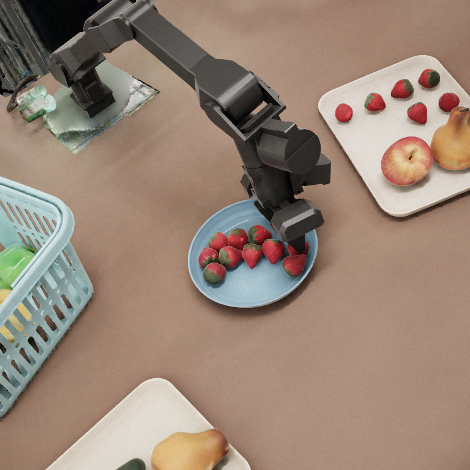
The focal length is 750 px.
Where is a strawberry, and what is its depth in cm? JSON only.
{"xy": [213, 275], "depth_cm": 110.4}
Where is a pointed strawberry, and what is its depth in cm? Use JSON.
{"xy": [432, 78], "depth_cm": 124.3}
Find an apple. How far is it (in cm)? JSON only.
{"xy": [397, 163], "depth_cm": 112.1}
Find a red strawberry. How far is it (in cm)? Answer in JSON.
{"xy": [346, 111], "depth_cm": 124.7}
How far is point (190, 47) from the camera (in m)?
0.994
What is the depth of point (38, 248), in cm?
119.5
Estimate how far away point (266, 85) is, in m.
0.978
